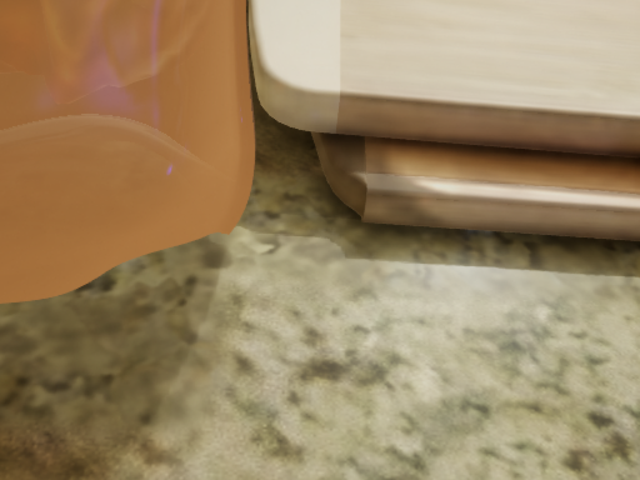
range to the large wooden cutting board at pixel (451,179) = 272mm
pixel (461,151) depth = 284mm
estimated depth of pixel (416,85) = 279mm
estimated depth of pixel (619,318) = 252mm
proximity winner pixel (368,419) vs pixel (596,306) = pixel (368,419)
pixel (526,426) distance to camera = 219mm
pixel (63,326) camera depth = 231mm
